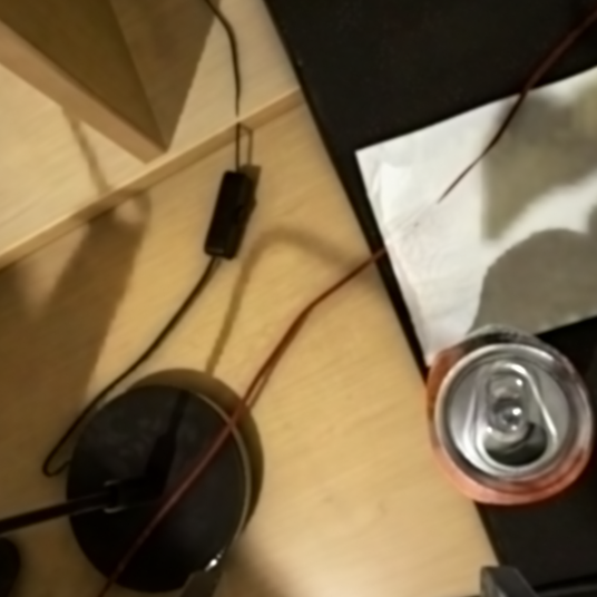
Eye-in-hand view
Question: Find the depth of the lamp cord switch seen at 222,248. Measure in cm. Reply in plain English.
Answer: The lamp cord switch seen at 222,248 sits 34.9 cm from the camera.

Question: Need the camera-distance difference: the point at 21,38 minus the orange soda can seen at 511,433. Measure in cm. Reply in plain English.
Answer: The point at 21,38 is more remote from the camera than the orange soda can seen at 511,433 by 6.3 cm.

Question: depth of the point at 114,115
Measure in cm. Reply in plain English.
Answer: The z-distance from the camera to the point at 114,115 is 32.3 cm.

Question: In three-dimensional space, how far apart are the black lamp cord seen at 173,321 and the orange soda can seen at 511,433? Measure in cm. Reply in plain English.
Answer: The Euclidean distance from the black lamp cord seen at 173,321 to the orange soda can seen at 511,433 measures 23.8 cm.

